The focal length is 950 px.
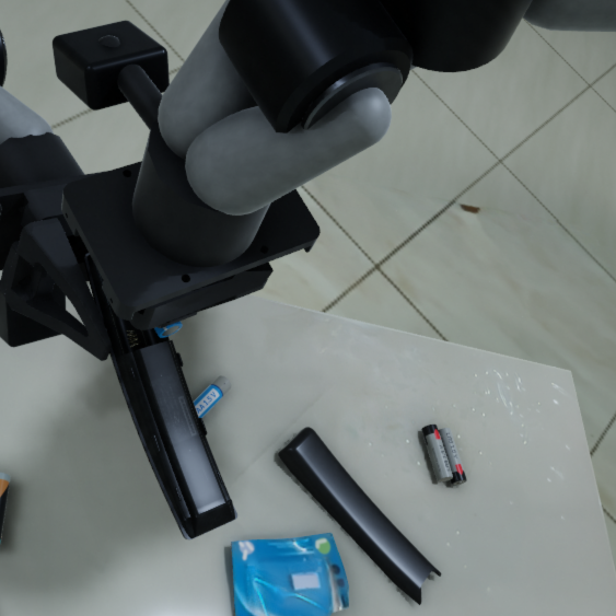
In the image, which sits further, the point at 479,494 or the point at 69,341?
the point at 479,494

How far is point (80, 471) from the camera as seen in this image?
0.68 m

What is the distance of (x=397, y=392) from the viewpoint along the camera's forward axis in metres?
0.86

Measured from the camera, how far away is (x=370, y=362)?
0.86m

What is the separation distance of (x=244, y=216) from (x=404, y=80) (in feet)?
0.27

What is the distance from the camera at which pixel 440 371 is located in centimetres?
89.7

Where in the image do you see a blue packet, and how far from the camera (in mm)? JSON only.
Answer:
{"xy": [280, 572], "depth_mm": 698}

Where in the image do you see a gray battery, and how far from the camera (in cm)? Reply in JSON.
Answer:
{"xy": [430, 438], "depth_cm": 83.4}

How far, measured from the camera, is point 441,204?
2327 millimetres

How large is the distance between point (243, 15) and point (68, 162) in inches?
10.06

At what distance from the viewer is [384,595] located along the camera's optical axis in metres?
0.75

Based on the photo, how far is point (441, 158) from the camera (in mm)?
2420

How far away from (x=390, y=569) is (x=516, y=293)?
63.59 inches

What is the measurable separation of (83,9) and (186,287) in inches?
73.26

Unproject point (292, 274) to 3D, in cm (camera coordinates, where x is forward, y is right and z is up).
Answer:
(198.3, -3.2, 7.1)

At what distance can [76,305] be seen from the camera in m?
0.52

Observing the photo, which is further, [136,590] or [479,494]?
[479,494]

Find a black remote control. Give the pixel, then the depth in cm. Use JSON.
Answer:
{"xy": [195, 465], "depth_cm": 50.7}

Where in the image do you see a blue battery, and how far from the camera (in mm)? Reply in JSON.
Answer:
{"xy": [210, 396], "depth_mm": 746}

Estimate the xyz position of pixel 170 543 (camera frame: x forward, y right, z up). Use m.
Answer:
(0.684, -0.100, -0.170)

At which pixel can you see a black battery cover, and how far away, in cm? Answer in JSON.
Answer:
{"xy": [323, 484], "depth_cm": 75.4}

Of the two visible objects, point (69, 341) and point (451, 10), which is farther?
point (69, 341)
